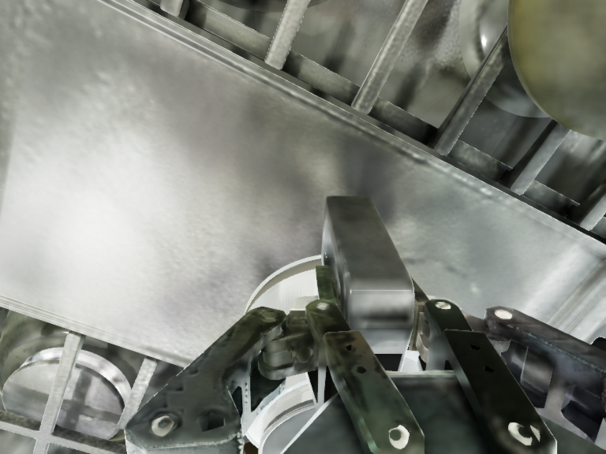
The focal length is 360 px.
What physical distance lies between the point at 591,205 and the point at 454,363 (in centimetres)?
22.1

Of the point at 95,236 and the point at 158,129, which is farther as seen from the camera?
the point at 95,236

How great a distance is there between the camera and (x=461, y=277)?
263 millimetres

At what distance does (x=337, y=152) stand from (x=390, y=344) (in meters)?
0.130

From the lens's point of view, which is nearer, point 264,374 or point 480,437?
point 480,437

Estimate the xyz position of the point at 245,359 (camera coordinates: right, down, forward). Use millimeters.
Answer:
(-16, 37, 99)

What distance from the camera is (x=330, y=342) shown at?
0.316 ft

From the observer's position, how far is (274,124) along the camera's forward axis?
0.218 metres

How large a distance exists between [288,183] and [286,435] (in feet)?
0.469

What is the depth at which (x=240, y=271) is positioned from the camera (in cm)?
25.7

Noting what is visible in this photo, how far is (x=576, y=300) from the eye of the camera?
0.895 ft

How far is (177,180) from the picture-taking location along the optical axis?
230 mm

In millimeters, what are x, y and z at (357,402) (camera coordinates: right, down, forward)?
(12, 38, 76)

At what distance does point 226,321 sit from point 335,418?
0.205 metres

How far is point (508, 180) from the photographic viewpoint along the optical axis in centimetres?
23.8

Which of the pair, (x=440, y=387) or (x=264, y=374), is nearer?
(x=440, y=387)

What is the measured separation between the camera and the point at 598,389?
95mm
